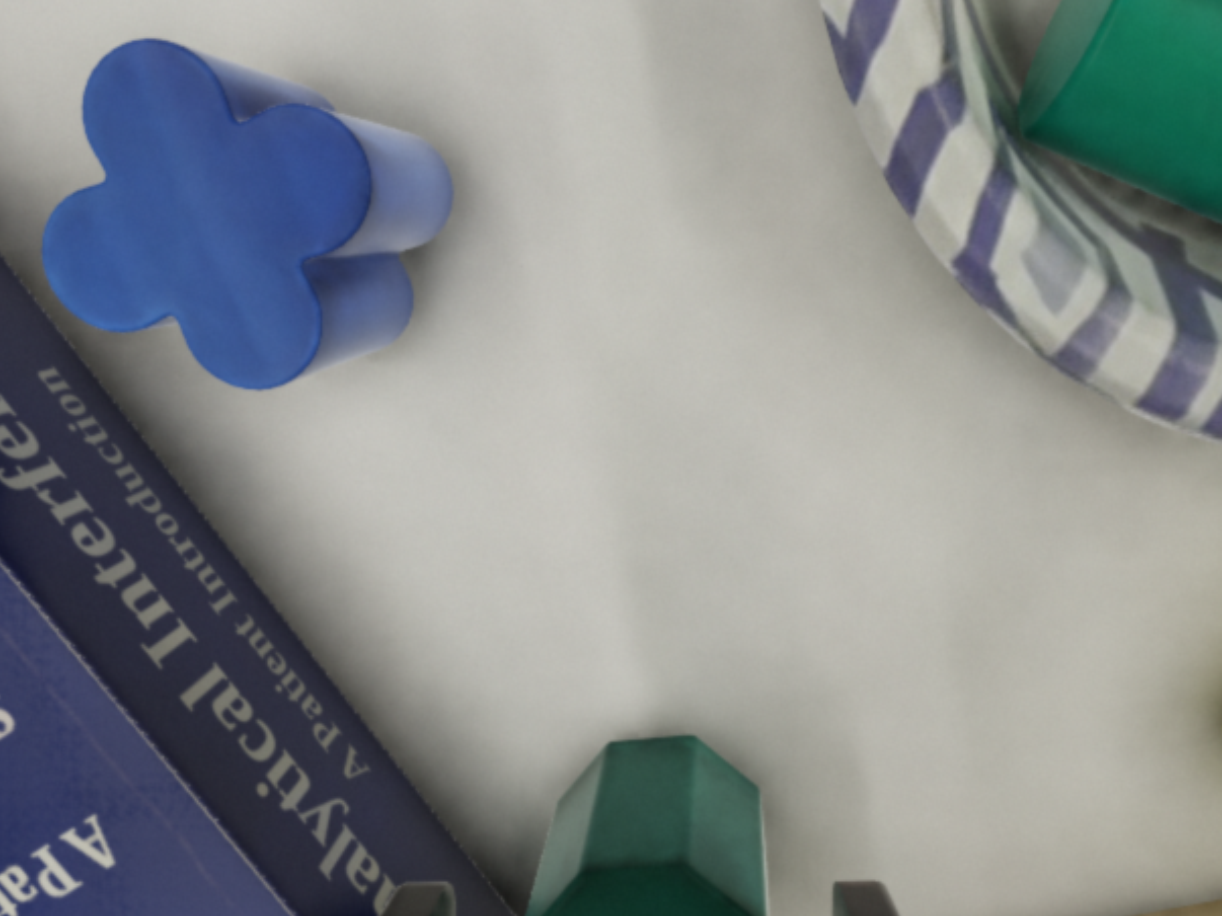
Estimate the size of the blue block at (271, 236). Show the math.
True size: about 4.7 cm
Endpoints: (105, 174), (413, 290)
Size in the image = sqrt((413 - 105)^2 + (290 - 174)^2) = 329 px
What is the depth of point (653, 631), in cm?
18.2
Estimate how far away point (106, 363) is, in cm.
17.3
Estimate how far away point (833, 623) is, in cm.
18.0
